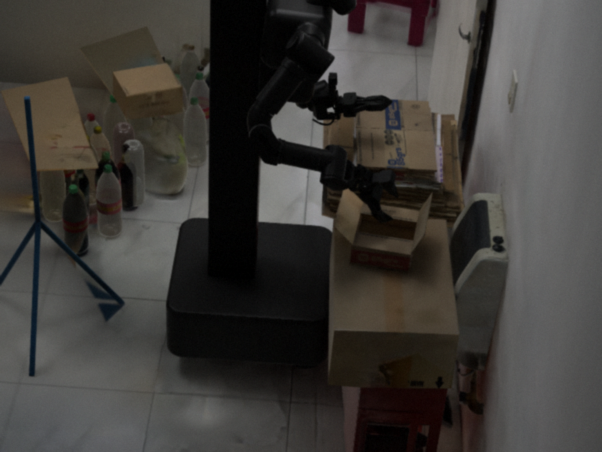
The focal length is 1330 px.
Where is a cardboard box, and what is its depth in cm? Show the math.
Position in the image: (393, 249)
Edges: (334, 219), (425, 233)
Span in the image = √((425 - 334)² + (233 - 219)²) = 92 px
Actual span ≈ 30.6 cm
Distance = focal length × actual span / span in the image = 1330 × 30.6 / 92 = 442.4 cm
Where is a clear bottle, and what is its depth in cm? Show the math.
Position in the image: (107, 213)
Edges: (96, 200), (121, 200)
Span in the image = 121 - 96 = 25 px
Actual span ≈ 10.4 cm
Distance = focal length × actual span / span in the image = 1330 × 10.4 / 25 = 553.3 cm
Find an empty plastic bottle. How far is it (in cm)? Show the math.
Position in the image: (194, 129)
Edges: (183, 131), (206, 131)
Span in the image = 206 - 183 = 23 px
Actual span ≈ 10.5 cm
Distance = focal length × actual span / span in the image = 1330 × 10.5 / 23 = 607.2 cm
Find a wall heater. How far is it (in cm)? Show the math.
Position in the image: (465, 248)
Edges: (475, 194), (486, 360)
Span in the image = √((486 - 475)² + (360 - 194)²) = 166 px
Actual span ≈ 56.8 cm
Distance = focal length × actual span / span in the image = 1330 × 56.8 / 166 = 455.1 cm
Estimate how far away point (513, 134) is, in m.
4.362
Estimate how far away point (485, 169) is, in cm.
497.2
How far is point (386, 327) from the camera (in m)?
4.238
